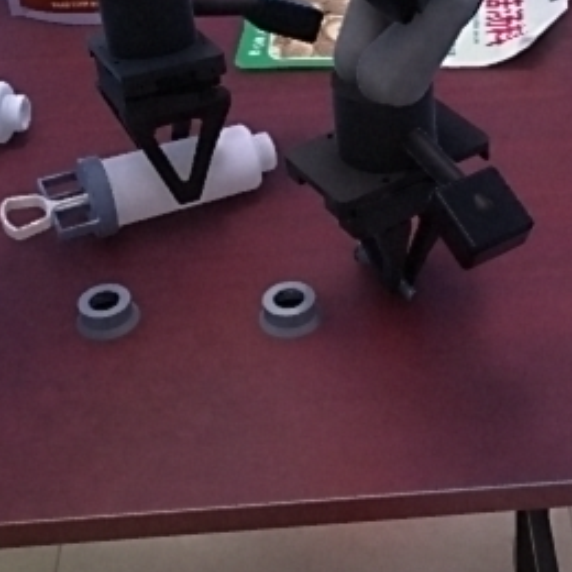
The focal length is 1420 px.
At what distance from the camera does the gray ring coupler near (306, 320) appear?
=> 83.5 centimeters.
Does the camera see the white syringe barrel near (141, 199) at a greater distance than the spot at pixel (86, 60)? Return a boolean.
=> False
Find which of the spot at pixel (194, 412) and the spot at pixel (207, 196) lies farther from the camera.
=> The spot at pixel (207, 196).
